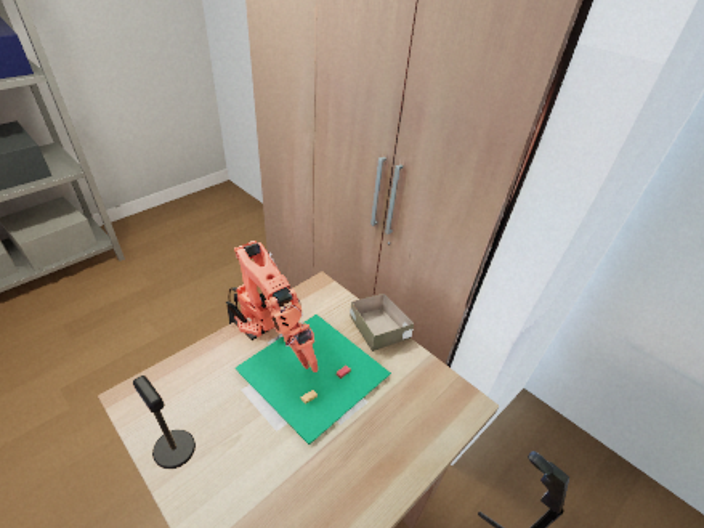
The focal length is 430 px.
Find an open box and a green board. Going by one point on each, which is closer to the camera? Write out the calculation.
Open box: at (388, 324), depth ≈ 109.6 cm
Green board: at (335, 400), depth ≈ 92.2 cm
Depths: 92.2 < 109.6
Closer: green board
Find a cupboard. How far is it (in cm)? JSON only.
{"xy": [287, 158], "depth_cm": 144.9}
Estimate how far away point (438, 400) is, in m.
0.944
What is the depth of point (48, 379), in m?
1.803
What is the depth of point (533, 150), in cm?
85.5
